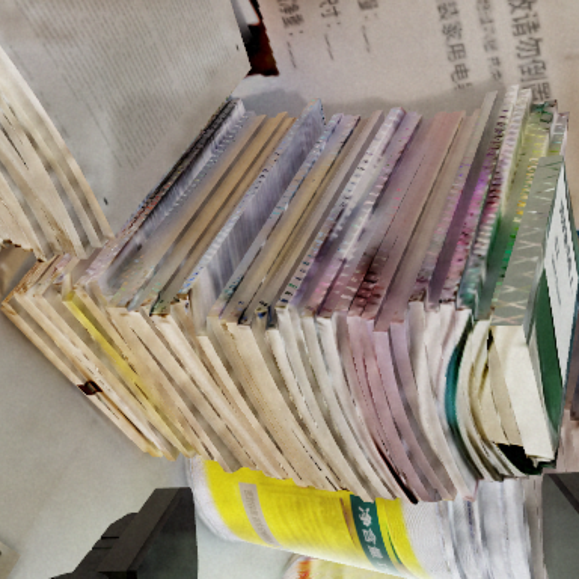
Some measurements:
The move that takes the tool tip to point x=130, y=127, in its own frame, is 17.0 centimetres to the left, 13.0 centimetres up and 39.1 centimetres forward.
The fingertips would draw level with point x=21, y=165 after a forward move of 32.7 centimetres.
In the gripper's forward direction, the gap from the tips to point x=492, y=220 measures 33.3 centimetres.
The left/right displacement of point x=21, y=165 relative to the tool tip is 22.4 centimetres to the left.
